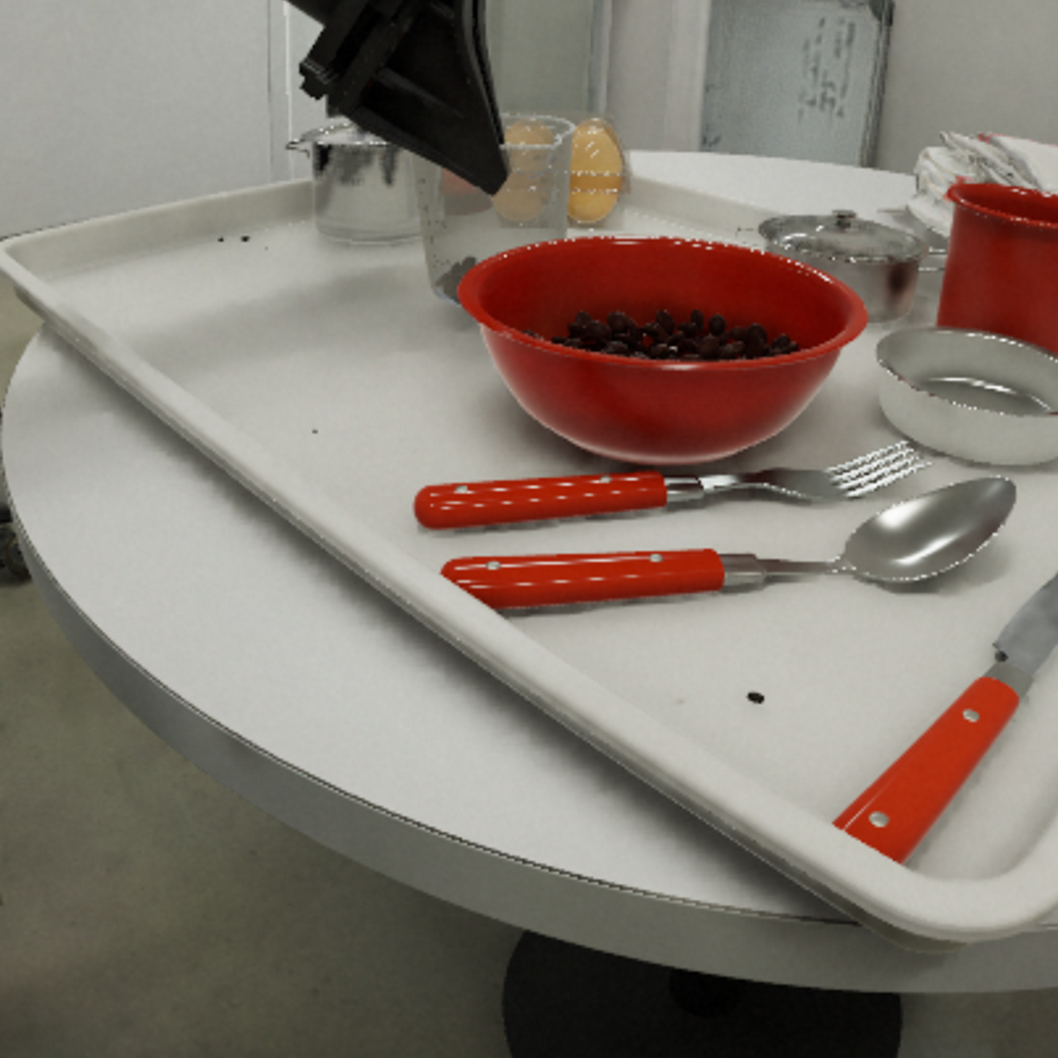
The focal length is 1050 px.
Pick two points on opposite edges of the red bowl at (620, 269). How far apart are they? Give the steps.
True size ~ 12.8 cm
Edges: (488, 350), (842, 350)
Apparent size = 842 - 488 = 354 px
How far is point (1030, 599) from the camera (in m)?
0.32
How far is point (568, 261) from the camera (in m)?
0.47
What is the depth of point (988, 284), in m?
0.49
